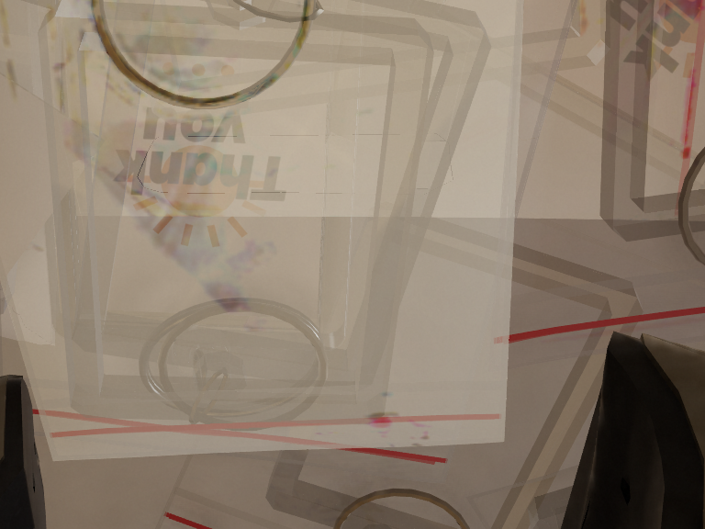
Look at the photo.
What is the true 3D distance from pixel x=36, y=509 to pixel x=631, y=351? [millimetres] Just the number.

64

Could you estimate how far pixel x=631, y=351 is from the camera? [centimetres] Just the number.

9.4

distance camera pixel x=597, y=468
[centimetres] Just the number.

10.1

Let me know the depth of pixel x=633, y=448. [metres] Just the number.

0.092

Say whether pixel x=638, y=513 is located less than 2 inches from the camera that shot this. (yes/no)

no

